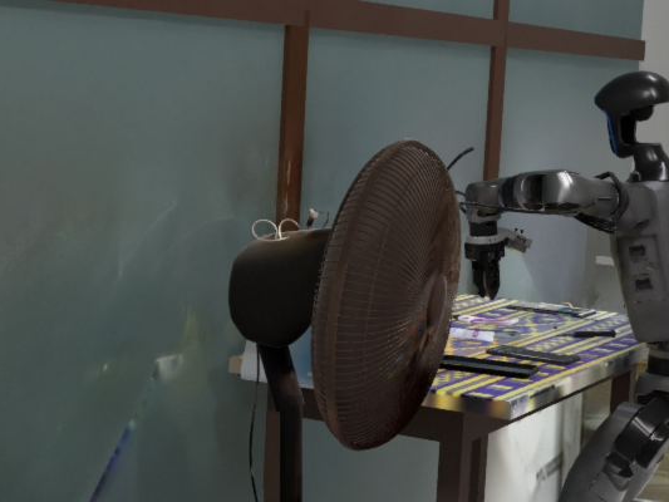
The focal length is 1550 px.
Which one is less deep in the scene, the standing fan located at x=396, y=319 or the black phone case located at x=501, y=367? standing fan
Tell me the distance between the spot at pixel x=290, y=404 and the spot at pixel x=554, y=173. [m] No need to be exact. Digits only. 0.6
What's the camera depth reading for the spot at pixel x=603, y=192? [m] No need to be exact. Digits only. 2.6
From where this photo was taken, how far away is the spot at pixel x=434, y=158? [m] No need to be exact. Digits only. 2.2
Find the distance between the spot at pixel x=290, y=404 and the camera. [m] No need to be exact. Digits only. 2.2
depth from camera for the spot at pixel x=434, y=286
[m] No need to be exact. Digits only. 2.1
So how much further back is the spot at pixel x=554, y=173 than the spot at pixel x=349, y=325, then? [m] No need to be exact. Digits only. 0.5
